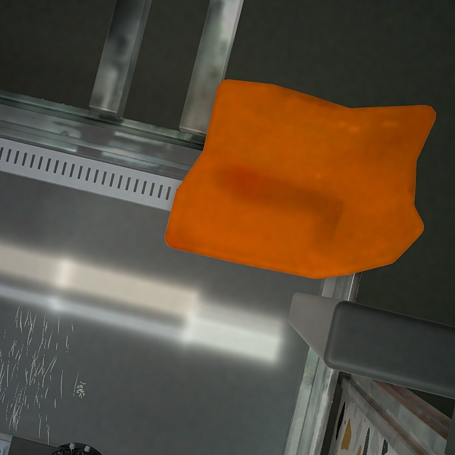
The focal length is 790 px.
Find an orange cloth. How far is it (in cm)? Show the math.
Position in the image: (362, 215)
Endpoints: (192, 167), (414, 198)
Apparent size = √((414 − 192)² + (198 − 167)²) = 224 px
Real size ≈ 28.9 cm
Distance = focal length × real size ÷ apparent size = 790 × 28.9 ÷ 224 = 101.9 cm
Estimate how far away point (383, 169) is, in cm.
102.0
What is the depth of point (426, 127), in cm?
101.5
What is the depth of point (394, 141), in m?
1.025
